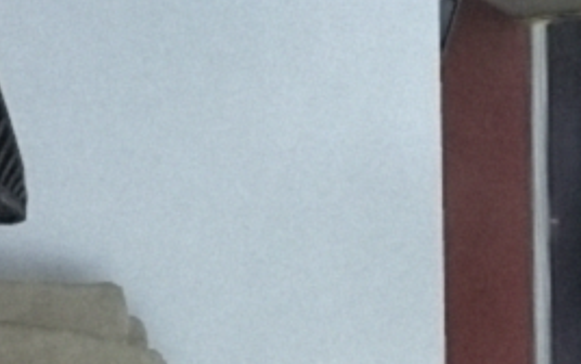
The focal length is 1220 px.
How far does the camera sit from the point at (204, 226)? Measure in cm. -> I'd estimate 37.5 centimetres.
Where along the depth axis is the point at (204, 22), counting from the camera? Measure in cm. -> Somewhere near 38.1 centimetres.
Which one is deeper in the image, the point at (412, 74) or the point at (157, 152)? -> Looks like the point at (412, 74).
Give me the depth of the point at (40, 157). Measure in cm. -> It's roughly 31.6 centimetres from the lens.
